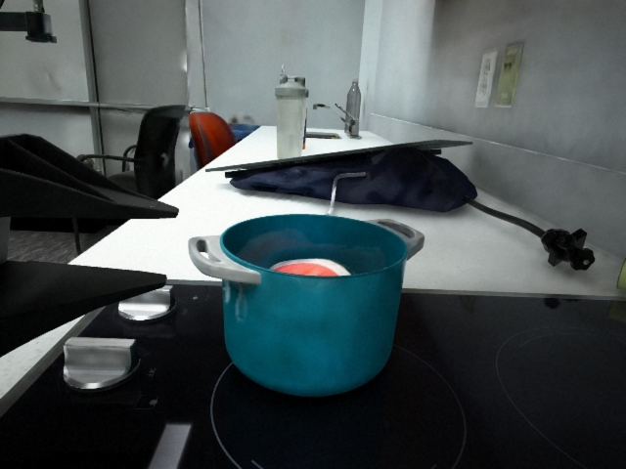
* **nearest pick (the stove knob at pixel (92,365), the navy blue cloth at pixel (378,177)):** The stove knob.
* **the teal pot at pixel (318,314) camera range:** 211 millimeters.
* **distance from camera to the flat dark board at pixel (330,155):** 703 millimeters.
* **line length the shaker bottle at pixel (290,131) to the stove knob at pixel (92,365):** 948 millimeters.
